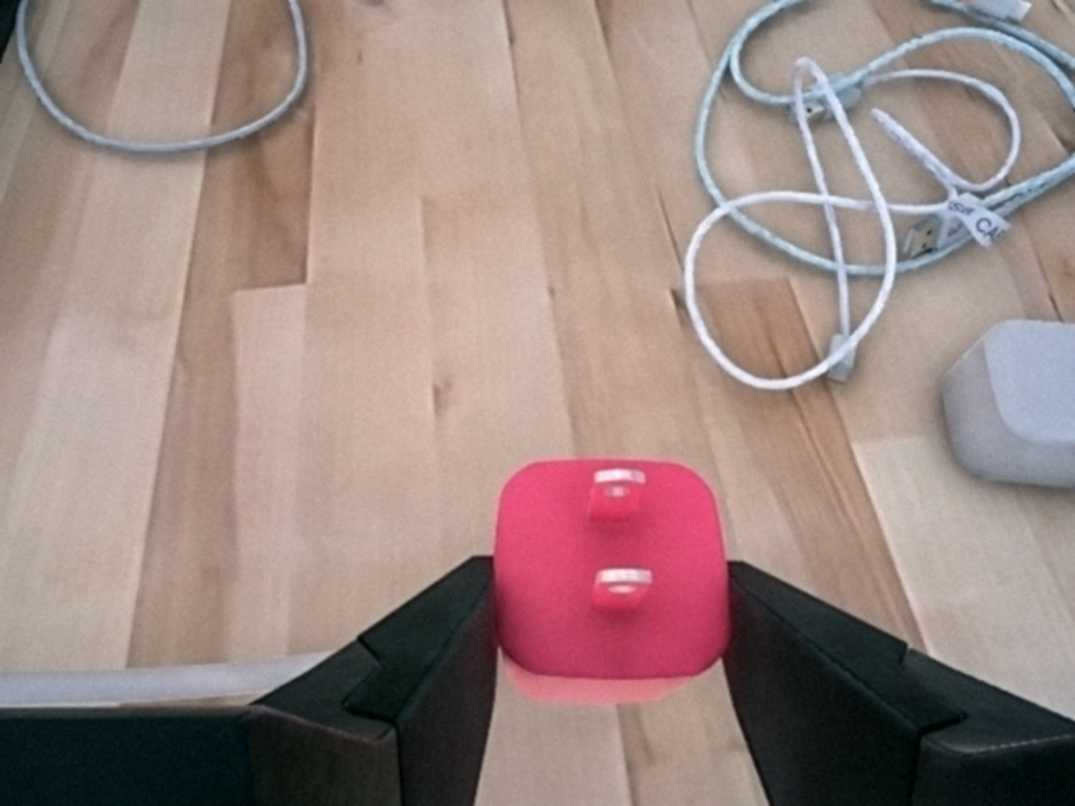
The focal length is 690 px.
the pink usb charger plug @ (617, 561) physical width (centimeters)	3
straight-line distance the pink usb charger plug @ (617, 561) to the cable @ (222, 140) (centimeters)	28
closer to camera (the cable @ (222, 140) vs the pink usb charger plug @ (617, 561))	pink usb charger plug
